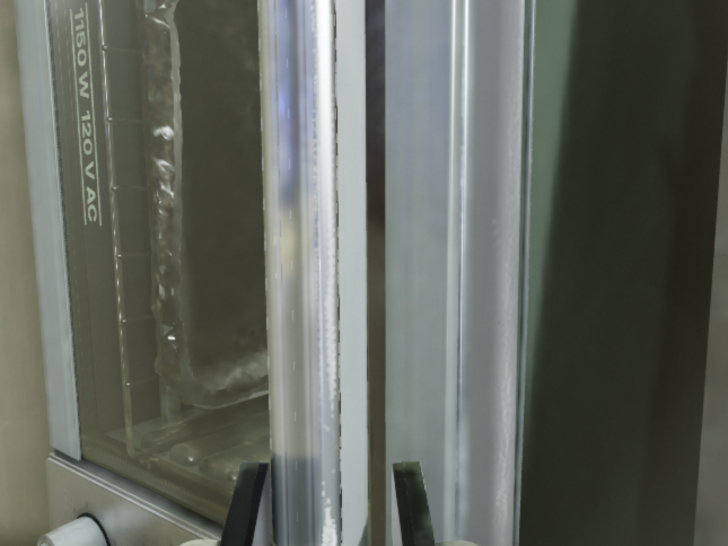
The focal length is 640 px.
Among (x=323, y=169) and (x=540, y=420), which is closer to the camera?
(x=323, y=169)

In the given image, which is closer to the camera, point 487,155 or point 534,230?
point 487,155

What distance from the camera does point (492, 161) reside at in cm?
18.5

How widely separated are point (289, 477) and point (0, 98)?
29.4 cm

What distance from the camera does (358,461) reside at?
0.15m

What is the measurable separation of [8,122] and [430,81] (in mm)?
270

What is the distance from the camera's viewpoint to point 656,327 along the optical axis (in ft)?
0.99

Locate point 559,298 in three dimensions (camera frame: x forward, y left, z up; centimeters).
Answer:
(22.4, -6.8, -0.9)

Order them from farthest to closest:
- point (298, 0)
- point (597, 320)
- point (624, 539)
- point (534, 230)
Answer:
point (624, 539) > point (597, 320) > point (534, 230) > point (298, 0)

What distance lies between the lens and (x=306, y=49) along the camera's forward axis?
13.4 cm

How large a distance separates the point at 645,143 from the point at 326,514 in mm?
207

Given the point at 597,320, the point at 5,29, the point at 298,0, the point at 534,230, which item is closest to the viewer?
the point at 298,0

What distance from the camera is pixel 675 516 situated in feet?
1.15

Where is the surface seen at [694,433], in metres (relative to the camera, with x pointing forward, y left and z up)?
(0.364, -0.185, -0.090)

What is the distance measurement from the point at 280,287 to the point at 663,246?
21.8cm

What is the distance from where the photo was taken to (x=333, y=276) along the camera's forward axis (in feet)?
0.45

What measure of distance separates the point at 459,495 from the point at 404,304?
0.06 meters

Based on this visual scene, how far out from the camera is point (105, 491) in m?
0.30

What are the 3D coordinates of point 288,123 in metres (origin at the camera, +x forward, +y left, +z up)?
(0.138, 0.016, 0.032)

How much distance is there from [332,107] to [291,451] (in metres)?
0.08

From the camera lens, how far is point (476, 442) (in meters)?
0.19

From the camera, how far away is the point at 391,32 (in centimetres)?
18.2

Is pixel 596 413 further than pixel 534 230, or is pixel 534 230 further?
pixel 596 413
